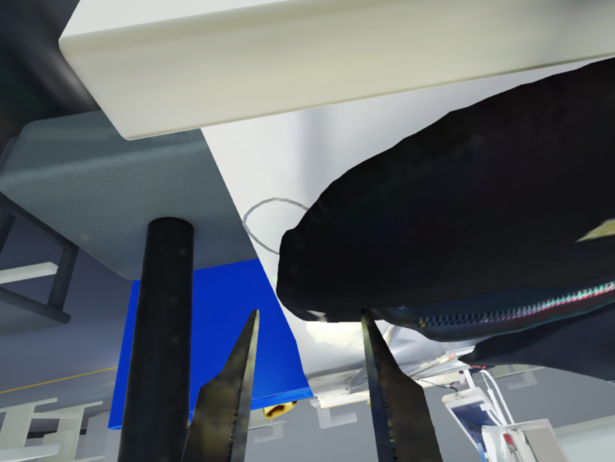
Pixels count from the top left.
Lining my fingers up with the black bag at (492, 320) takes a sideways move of 11.0 cm right.
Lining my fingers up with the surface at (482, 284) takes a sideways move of 8.5 cm right.
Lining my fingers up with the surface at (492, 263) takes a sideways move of 7.6 cm right.
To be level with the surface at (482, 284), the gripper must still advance 2.1 cm.
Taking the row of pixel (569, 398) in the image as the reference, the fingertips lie above it.
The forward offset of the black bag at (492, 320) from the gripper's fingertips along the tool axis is 2.6 cm.
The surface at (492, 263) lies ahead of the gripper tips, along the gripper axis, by 1.3 cm.
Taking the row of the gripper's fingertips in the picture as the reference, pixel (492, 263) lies above it.
